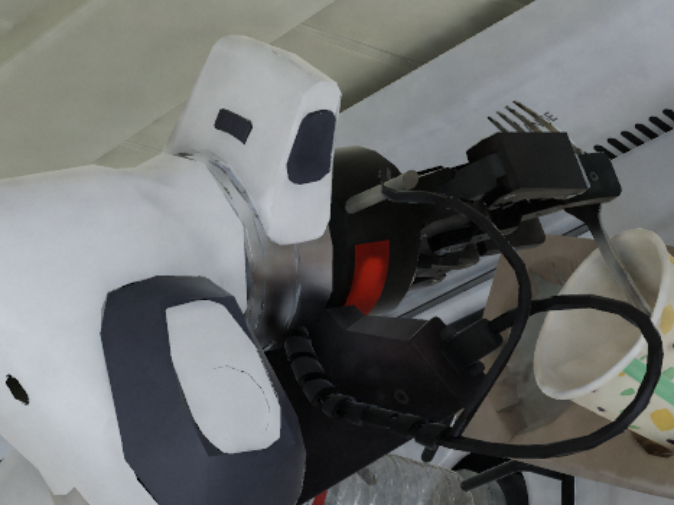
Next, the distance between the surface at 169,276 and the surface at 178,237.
0.02 meters
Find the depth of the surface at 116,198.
1.52 meters
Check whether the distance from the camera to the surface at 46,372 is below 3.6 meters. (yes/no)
Yes
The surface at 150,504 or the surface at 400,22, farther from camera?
The surface at 400,22
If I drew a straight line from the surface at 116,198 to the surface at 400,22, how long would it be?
0.49 meters
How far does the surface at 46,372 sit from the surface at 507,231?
0.27 meters
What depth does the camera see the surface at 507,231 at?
1.66 meters
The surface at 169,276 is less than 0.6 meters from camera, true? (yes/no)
No
